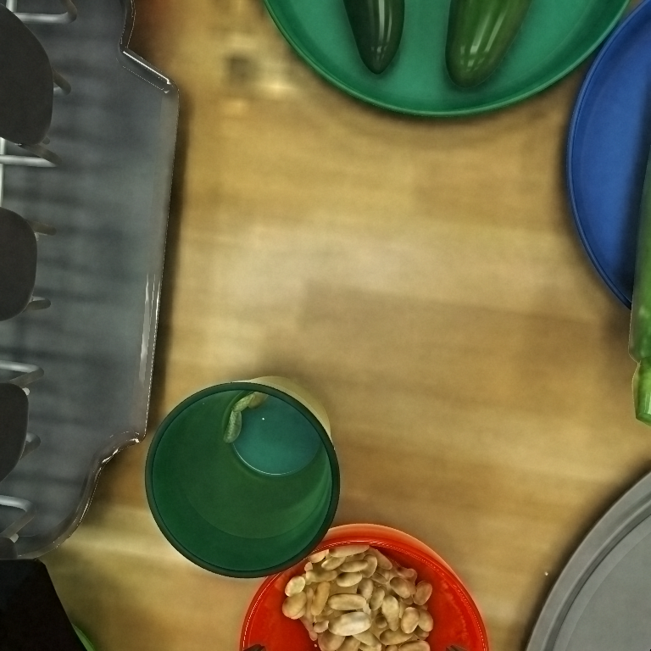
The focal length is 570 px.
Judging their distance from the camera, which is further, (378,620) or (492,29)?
(378,620)

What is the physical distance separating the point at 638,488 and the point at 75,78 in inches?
13.37

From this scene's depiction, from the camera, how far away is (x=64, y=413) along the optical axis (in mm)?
287

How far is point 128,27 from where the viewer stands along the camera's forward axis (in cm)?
27.0

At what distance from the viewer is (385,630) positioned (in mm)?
296

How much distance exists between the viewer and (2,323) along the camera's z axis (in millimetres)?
286

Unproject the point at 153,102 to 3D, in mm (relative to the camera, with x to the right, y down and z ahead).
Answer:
(-84, -109, 280)

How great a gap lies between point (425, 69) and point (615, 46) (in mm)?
87

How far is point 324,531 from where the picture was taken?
0.219 m

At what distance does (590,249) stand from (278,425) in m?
0.174

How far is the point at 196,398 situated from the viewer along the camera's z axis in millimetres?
219

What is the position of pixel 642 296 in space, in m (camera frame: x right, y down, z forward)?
(0.136, -0.013, 0.246)

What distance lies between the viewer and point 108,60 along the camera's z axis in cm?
27.9

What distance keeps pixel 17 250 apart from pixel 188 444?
0.349ft

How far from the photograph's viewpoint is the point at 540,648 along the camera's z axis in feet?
0.945

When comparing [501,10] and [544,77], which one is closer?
[501,10]

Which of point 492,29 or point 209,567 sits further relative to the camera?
point 492,29
